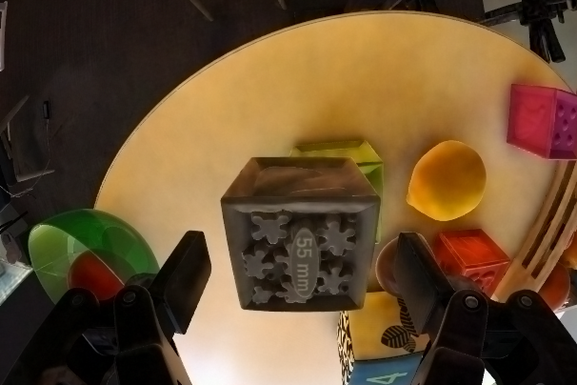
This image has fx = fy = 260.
I'm teleoperating. How do I nudge the gripper in its own frame to get to the spot at (95, 274)? Round it.
Left: 19 centimeters, down: 8 centimeters and forward: 3 centimeters
I'm teleoperating. How do I nudge the gripper in its own frame to get to the yellow lemon seen at (449, 163)? Round it.
Right: 9 centimeters, up: 2 centimeters and forward: 5 centimeters
I'm teleoperating. How do I nudge the gripper in its own frame to get to the spot at (337, 30)? Round it.
Right: 2 centimeters, up: 11 centimeters and forward: 9 centimeters
